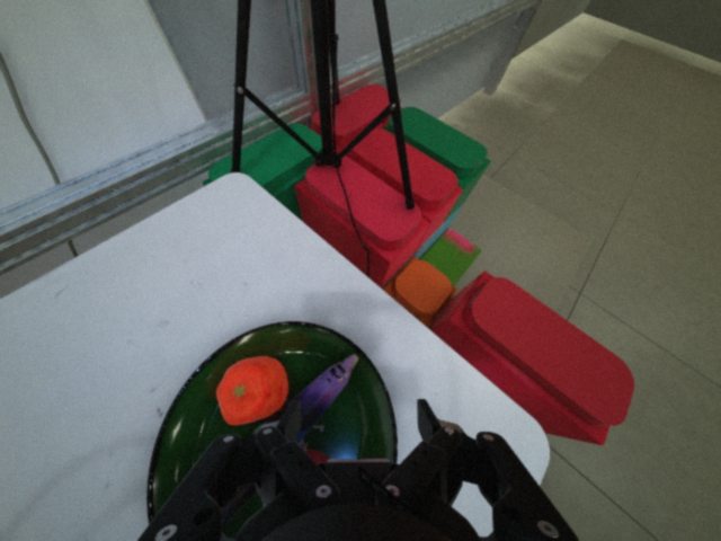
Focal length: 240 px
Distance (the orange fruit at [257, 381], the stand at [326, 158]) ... 47 centimetres.
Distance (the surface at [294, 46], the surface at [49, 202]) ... 58 centimetres.
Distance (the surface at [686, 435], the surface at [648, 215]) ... 102 centimetres.
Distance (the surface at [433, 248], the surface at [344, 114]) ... 52 centimetres.
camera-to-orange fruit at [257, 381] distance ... 22 centimetres.
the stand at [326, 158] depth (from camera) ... 53 centimetres.
